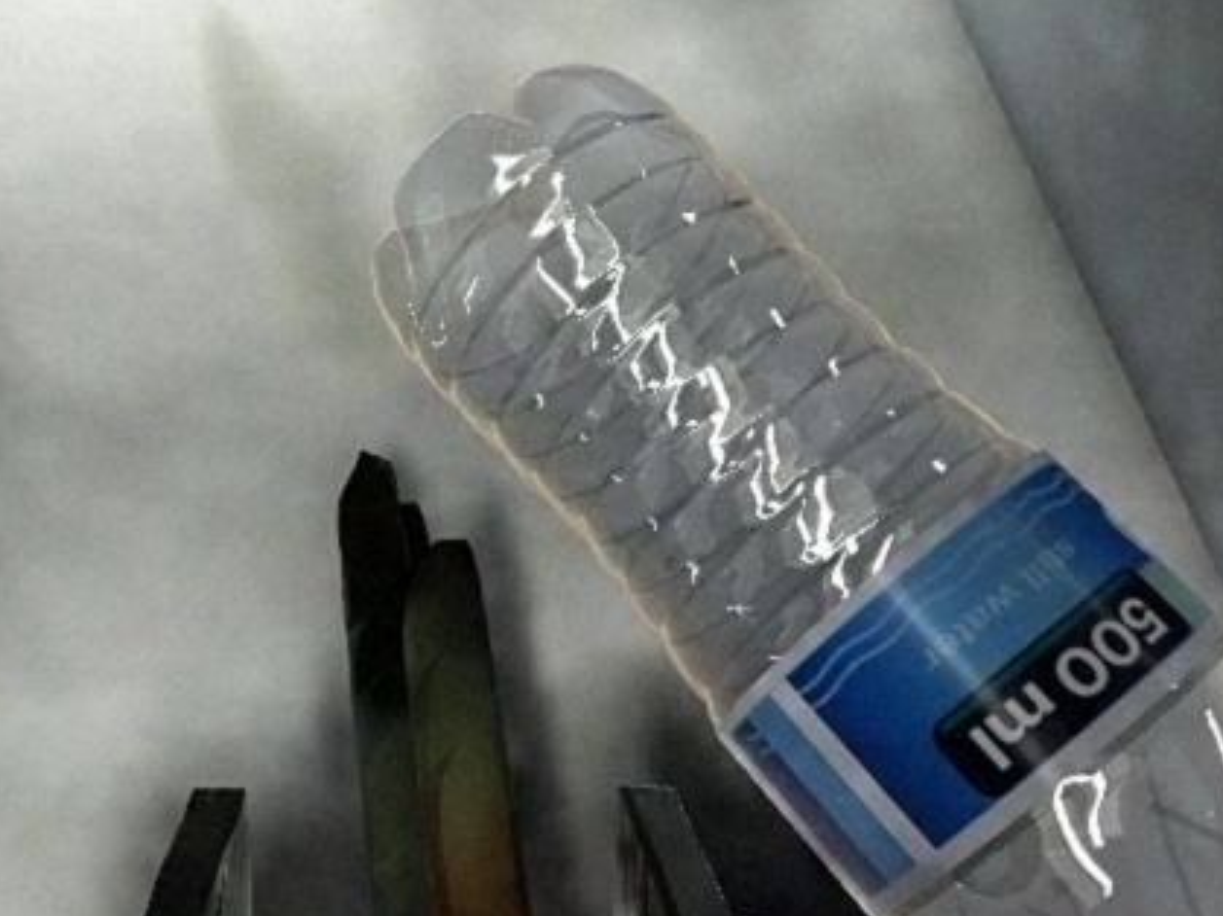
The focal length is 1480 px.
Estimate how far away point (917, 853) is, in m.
0.193
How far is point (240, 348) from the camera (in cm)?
28.3
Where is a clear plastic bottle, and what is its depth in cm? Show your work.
Position in the image: (672, 369)
Edge pixels: (713, 726), (1050, 455)
Size in the image = sqrt((1050 - 713)**2 + (726 - 455)**2) = 432 px
True size ~ 6.2 cm
Depth = focal length * true size / size in the image = 1480 * 6.2 / 432 = 21.2 cm
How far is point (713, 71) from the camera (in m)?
0.317
